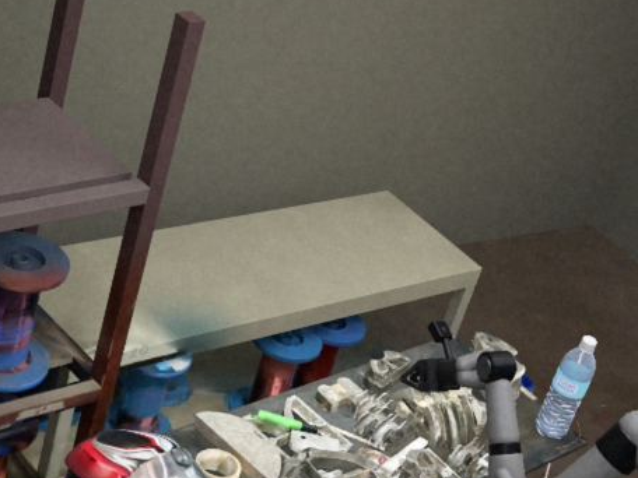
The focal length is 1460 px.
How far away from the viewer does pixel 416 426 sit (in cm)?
325.0

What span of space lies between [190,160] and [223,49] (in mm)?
408

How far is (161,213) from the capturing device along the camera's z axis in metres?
4.88

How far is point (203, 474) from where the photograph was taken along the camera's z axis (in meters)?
2.77

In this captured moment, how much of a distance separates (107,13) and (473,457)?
6.058ft

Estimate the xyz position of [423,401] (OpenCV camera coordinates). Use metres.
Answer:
(0.230, 0.359, 3.235)

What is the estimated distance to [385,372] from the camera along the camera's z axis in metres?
3.32

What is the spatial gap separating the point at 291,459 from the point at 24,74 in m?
1.77

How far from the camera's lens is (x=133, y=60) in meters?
4.44

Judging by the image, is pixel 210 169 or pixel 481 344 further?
pixel 210 169

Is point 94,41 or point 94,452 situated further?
point 94,41

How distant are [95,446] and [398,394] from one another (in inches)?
31.43

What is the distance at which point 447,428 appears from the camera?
129.07 inches

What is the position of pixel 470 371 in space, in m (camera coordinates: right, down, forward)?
(0.306, 0.266, 2.956)

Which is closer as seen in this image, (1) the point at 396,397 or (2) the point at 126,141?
(1) the point at 396,397

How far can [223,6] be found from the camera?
4525 mm

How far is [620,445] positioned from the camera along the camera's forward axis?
2.73 m
